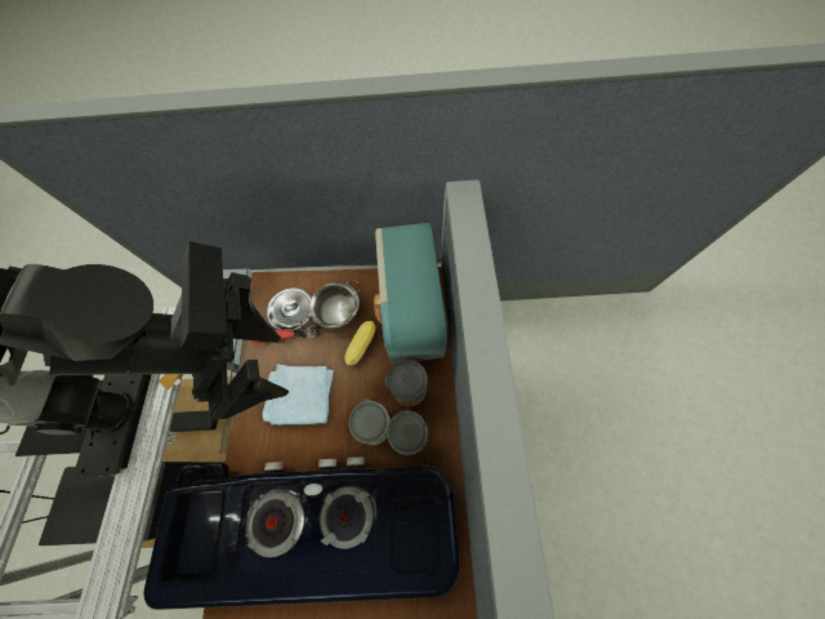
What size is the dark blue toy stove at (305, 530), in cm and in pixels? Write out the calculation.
True span ≈ 43.4 cm
Opposite edges: (156, 537), (456, 524)
Span in the image = √((456 − 156)² + (537 − 524)²) = 300 px
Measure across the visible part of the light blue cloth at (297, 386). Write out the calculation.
True span ≈ 10.0 cm
Opposite edges: (296, 423), (299, 366)
Span in the image = √((299 − 296)² + (423 − 366)²) = 57 px
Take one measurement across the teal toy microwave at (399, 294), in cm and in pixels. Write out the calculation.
True span ≈ 11.4 cm
Opposite edges: (374, 298), (442, 288)
Span in the image = √((442 − 374)² + (298 − 288)²) = 69 px
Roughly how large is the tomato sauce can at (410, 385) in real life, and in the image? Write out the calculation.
True span ≈ 7.6 cm
Opposite edges: (392, 366), (423, 398)
Span in the image = √((423 − 392)² + (398 − 366)²) = 45 px
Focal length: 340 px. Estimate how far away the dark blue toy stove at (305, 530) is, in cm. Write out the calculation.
Distance from the camera = focal length × true span / span in the image = 340 × 43.4 / 300 = 49.2 cm
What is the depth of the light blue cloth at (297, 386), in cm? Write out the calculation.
Distance from the camera = focal length × true span / span in the image = 340 × 10.0 / 57 = 59.6 cm
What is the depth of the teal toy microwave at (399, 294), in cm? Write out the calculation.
Distance from the camera = focal length × true span / span in the image = 340 × 11.4 / 69 = 56.2 cm
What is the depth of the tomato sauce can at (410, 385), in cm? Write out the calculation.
Distance from the camera = focal length × true span / span in the image = 340 × 7.6 / 45 = 57.4 cm
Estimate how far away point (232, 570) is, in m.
0.470
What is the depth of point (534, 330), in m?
1.400
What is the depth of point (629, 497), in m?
1.141
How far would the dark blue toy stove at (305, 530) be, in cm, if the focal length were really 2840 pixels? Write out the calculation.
Distance from the camera = focal length × true span / span in the image = 2840 × 43.4 / 300 = 410.9 cm
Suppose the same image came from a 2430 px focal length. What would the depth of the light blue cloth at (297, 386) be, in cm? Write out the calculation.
Distance from the camera = focal length × true span / span in the image = 2430 × 10.0 / 57 = 426.3 cm
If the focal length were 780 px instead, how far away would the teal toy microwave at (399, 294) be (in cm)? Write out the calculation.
Distance from the camera = focal length × true span / span in the image = 780 × 11.4 / 69 = 128.9 cm
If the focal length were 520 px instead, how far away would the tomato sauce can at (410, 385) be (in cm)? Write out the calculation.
Distance from the camera = focal length × true span / span in the image = 520 × 7.6 / 45 = 87.8 cm
